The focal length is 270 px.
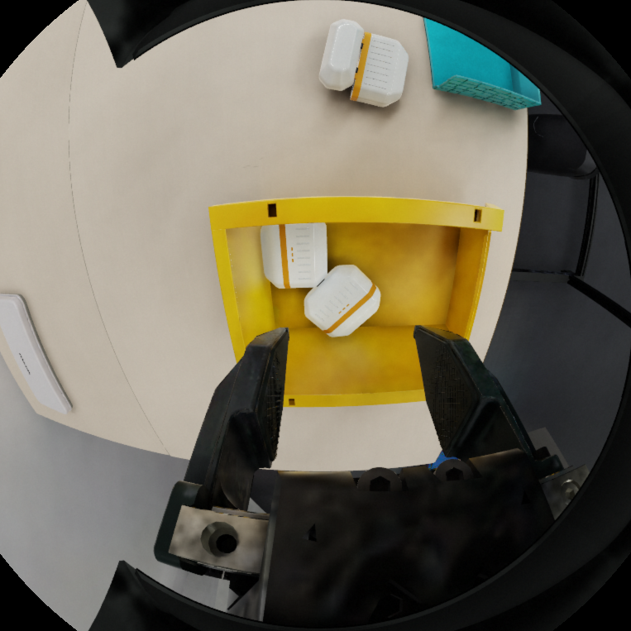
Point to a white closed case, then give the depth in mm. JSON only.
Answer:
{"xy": [355, 302], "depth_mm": 185}

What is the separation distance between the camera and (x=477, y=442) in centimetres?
6.1

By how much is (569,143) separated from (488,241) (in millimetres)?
304

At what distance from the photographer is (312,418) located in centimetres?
28.0

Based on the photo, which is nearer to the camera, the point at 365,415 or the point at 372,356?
the point at 372,356

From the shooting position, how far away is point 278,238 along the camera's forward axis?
165 millimetres

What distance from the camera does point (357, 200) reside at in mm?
105

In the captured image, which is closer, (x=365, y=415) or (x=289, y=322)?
(x=289, y=322)

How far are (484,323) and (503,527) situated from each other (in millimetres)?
245

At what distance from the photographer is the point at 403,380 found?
16.3 centimetres

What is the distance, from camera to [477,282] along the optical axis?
0.158 meters

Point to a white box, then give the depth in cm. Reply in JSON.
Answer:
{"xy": [35, 366], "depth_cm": 24.4}

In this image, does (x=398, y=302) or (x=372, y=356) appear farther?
(x=398, y=302)

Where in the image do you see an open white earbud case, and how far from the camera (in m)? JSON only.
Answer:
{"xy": [366, 68], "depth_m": 0.114}

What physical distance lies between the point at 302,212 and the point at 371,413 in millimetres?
234

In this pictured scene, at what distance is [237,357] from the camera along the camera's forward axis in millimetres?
144

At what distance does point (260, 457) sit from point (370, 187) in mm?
174

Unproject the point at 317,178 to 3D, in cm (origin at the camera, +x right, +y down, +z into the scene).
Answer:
(0.1, -9.4, 17.0)

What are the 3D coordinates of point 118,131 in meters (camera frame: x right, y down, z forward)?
(-0.159, -0.149, 0.143)

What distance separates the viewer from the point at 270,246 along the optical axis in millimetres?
168
